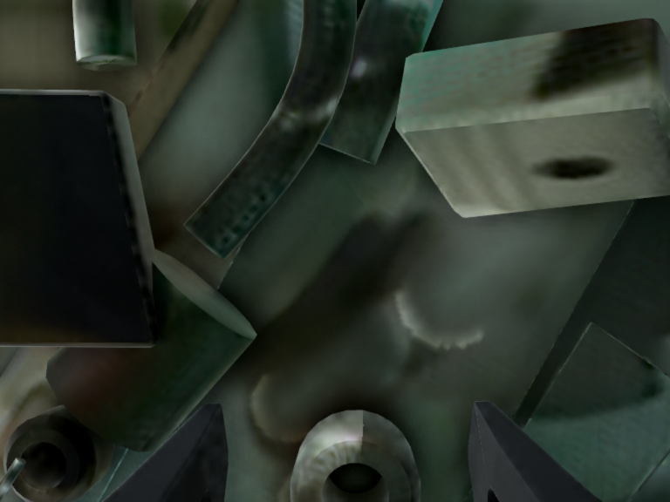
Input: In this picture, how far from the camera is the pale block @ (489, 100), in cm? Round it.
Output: 9cm
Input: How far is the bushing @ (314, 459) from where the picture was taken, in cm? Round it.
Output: 11cm
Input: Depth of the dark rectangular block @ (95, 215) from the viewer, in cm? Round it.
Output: 10cm
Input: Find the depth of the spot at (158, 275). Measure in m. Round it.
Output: 0.10m
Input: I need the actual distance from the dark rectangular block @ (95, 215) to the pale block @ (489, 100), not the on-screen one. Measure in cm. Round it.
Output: 6cm
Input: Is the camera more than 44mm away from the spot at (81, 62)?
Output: yep
